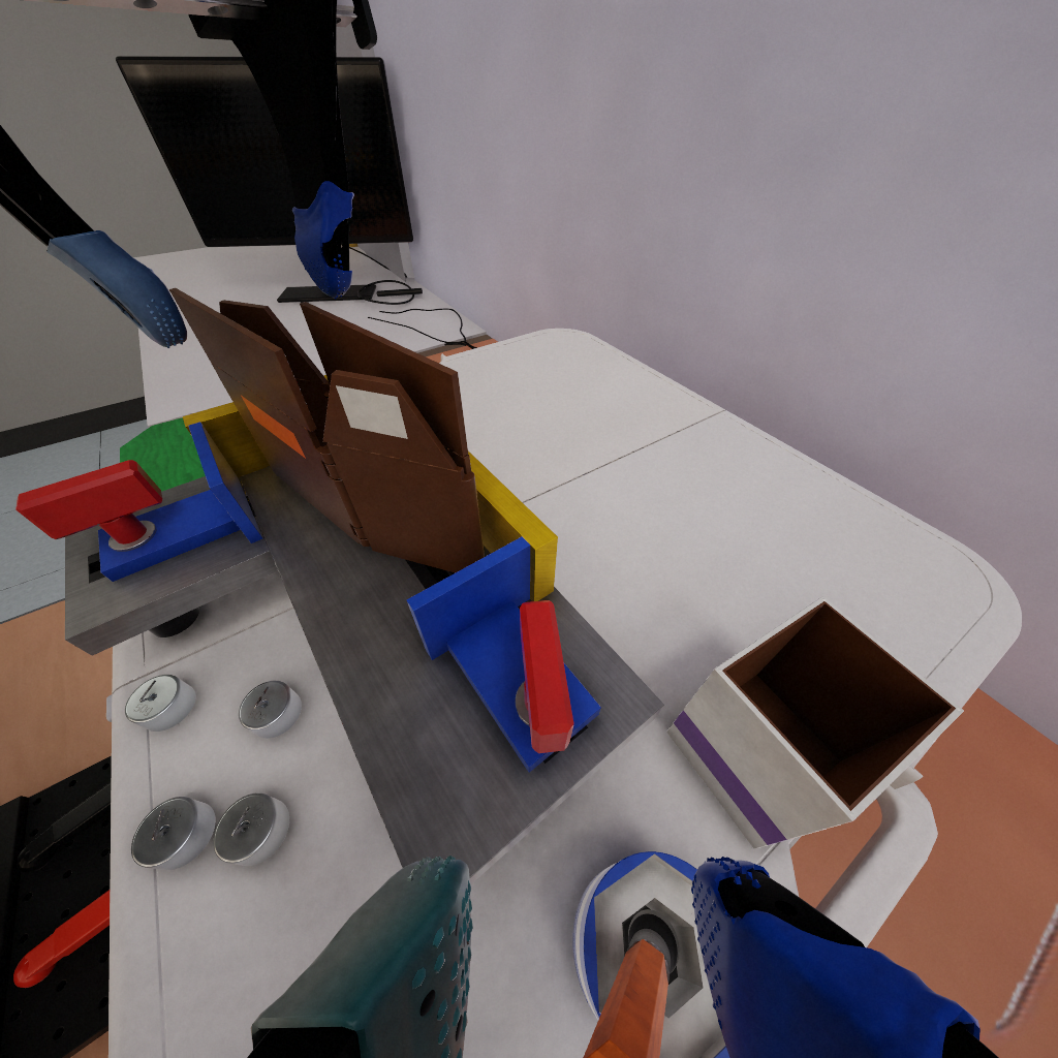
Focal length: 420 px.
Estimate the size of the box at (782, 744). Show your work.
True size: about 9.7 cm
Opposite edges: (721, 805), (884, 646)
Apparent size = sqrt((884 - 721)^2 + (805 - 646)^2) = 228 px
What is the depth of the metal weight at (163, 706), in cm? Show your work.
True size: about 2.7 cm
Opposite edges: (137, 688), (182, 719)
Apparent size = sqrt((182 - 137)^2 + (719 - 688)^2) = 55 px
Distance = focal length * true size / apparent size = 420 * 2.7 / 55 = 20.6 cm
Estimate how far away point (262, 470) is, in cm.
26.4
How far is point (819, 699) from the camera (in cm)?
20.2
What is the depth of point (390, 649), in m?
0.184
